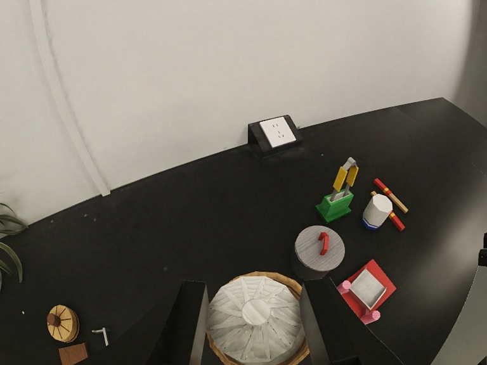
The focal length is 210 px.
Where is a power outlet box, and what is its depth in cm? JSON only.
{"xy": [277, 142], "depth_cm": 59.0}
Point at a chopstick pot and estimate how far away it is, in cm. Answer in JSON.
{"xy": [373, 210], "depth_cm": 38.7}
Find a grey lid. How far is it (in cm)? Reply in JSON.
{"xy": [325, 251], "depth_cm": 30.2}
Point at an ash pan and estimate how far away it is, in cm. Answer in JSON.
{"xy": [363, 287], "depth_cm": 30.0}
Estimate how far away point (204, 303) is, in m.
0.080
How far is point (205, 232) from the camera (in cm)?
42.1
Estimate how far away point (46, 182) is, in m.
0.379
